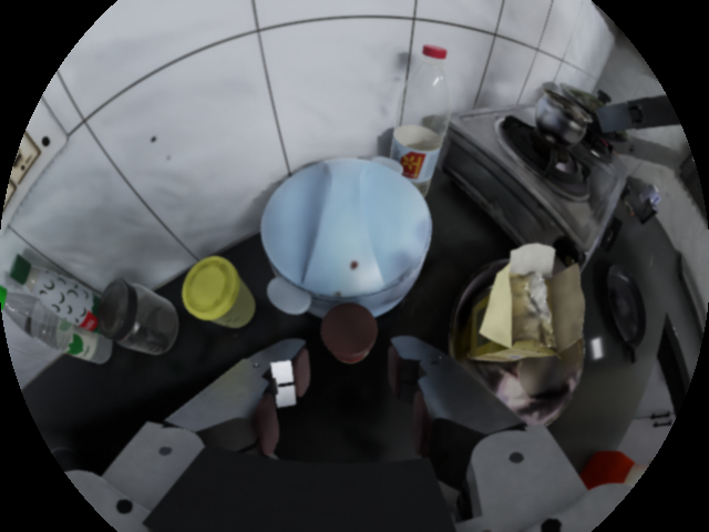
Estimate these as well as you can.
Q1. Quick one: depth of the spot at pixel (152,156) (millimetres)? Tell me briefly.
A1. The range from the camera to the spot at pixel (152,156) is 191 mm.

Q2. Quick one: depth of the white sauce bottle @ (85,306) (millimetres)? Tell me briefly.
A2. The range from the camera to the white sauce bottle @ (85,306) is 204 mm.

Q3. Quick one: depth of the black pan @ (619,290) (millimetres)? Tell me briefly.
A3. The range from the camera to the black pan @ (619,290) is 329 mm.

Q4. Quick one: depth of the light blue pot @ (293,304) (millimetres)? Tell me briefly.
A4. The range from the camera to the light blue pot @ (293,304) is 236 mm.

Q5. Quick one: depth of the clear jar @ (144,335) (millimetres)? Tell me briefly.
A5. The range from the camera to the clear jar @ (144,335) is 238 mm.

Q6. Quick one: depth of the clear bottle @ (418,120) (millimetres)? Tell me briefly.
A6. The range from the camera to the clear bottle @ (418,120) is 269 mm.

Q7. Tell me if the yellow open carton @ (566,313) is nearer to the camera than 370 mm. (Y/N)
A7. Y

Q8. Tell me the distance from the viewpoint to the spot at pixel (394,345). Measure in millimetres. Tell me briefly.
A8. The spot at pixel (394,345) lies at roughly 165 mm from the camera.

